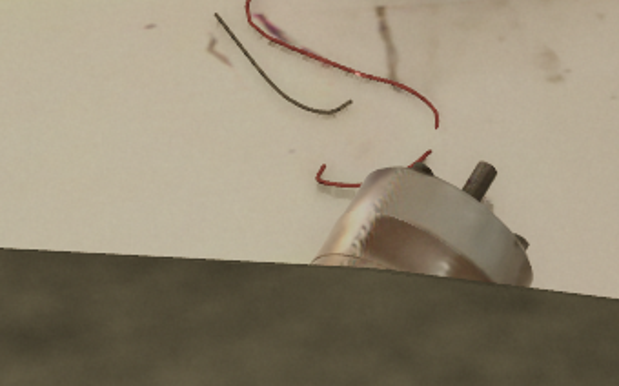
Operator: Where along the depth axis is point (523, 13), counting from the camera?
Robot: ~1.33 meters
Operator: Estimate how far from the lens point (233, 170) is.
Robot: ~1.29 meters
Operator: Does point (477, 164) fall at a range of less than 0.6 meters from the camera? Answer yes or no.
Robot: no
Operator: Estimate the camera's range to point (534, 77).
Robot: ~1.31 meters
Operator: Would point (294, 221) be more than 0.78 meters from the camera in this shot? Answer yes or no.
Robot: yes
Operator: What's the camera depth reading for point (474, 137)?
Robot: ~1.30 meters
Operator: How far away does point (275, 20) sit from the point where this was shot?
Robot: ~1.34 meters
